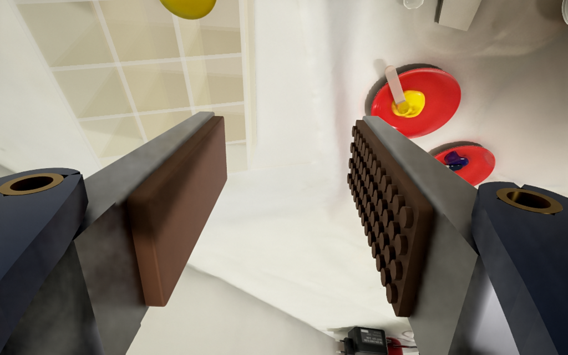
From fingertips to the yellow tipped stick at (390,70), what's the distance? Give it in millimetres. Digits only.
149
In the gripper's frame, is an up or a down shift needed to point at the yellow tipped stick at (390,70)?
up
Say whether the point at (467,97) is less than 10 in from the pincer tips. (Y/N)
Y
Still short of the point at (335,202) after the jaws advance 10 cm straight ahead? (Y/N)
Y
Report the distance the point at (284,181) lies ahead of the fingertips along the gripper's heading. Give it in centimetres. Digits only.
16.4
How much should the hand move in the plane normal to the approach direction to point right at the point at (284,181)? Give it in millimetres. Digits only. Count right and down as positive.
-6, 82
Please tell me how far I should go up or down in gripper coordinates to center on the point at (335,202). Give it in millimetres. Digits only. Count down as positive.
124
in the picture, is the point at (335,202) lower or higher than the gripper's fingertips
lower
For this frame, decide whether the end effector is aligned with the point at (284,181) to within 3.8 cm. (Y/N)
N
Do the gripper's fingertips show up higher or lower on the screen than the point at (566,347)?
higher
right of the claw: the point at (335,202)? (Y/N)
Y
